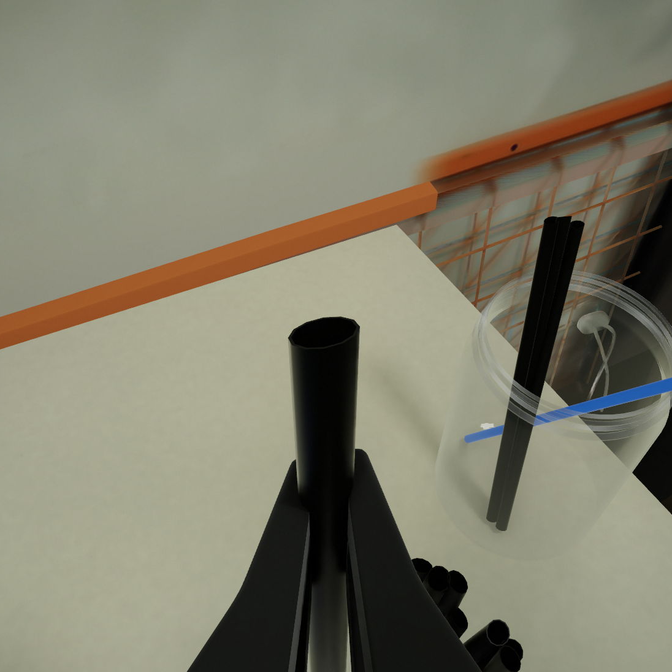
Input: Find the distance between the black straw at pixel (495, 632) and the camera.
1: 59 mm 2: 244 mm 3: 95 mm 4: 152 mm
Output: 2
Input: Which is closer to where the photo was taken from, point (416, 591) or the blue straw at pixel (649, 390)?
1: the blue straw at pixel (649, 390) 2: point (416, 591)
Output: 2
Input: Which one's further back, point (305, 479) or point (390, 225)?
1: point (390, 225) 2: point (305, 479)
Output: 1
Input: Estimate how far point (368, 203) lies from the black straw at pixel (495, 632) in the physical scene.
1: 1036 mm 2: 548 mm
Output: 2
